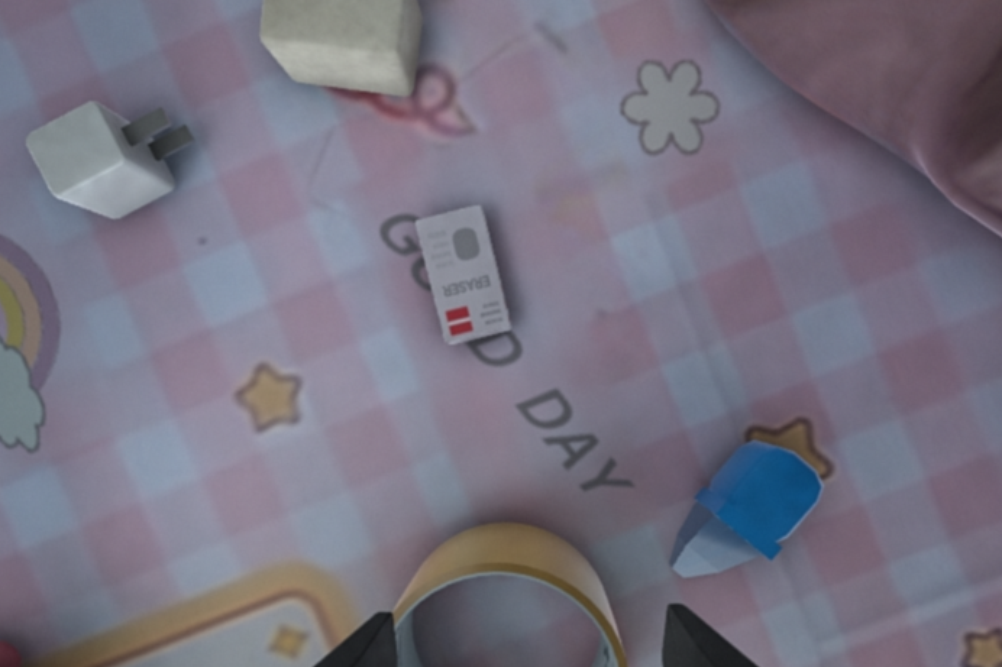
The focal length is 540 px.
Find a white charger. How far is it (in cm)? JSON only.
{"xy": [113, 181], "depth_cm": 18.9}
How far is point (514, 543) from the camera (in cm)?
18.7
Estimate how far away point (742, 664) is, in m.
0.078
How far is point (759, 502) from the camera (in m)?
0.185
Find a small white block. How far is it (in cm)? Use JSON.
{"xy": [458, 239], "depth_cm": 19.8}
